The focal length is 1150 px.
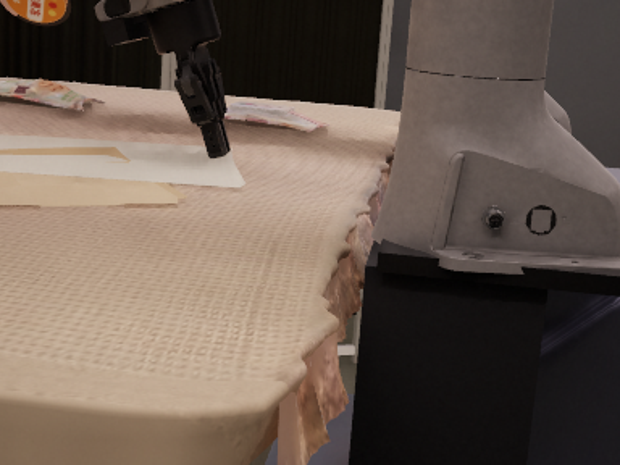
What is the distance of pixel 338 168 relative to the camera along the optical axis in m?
1.310

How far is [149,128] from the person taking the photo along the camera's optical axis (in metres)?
1.513

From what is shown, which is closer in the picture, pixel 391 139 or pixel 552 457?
pixel 552 457

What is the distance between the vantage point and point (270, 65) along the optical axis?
262.1cm

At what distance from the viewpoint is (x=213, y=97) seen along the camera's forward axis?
1.276 meters

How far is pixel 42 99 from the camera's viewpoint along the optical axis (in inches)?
63.58

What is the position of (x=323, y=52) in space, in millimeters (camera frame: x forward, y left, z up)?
(2668, -32, 416)

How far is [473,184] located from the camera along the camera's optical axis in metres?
0.874

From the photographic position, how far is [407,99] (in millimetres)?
911

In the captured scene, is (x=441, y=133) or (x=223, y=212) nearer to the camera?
(x=441, y=133)

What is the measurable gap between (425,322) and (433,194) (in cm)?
10.0

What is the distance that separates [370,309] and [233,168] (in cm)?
39.1

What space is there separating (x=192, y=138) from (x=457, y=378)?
0.656 meters

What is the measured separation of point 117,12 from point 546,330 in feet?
1.870

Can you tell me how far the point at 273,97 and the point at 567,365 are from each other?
5.341 ft

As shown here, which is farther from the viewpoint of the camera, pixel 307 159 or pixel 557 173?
pixel 307 159

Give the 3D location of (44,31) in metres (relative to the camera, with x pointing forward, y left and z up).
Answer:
(2.275, 0.526, 0.398)

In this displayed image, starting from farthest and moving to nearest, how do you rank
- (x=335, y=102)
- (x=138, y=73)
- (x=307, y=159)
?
(x=335, y=102) → (x=138, y=73) → (x=307, y=159)

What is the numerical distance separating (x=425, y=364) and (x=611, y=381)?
0.283 m

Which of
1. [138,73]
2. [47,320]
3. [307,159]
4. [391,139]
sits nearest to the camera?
[47,320]

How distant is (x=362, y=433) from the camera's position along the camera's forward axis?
36.43 inches

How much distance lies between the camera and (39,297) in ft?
2.441

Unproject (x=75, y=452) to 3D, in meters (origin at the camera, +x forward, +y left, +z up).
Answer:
(0.582, 0.119, -0.112)
